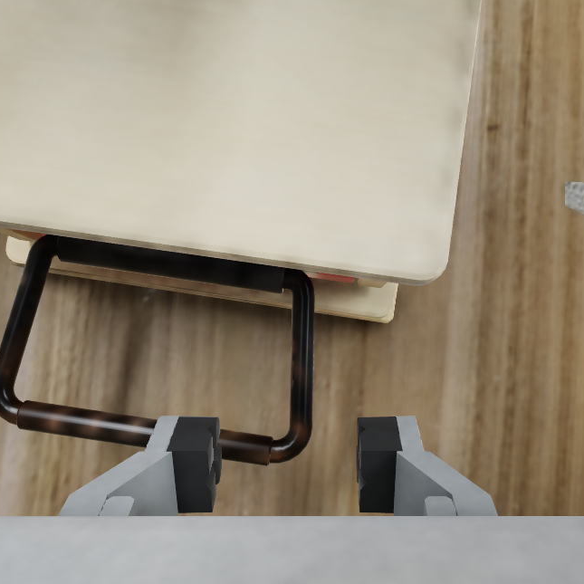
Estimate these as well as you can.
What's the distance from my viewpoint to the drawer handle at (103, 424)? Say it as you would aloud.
One hundred ninety-eight millimetres
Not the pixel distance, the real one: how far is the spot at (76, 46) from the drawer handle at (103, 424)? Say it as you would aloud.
One hundred seven millimetres
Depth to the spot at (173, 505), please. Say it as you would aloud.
One hundred fifty-three millimetres
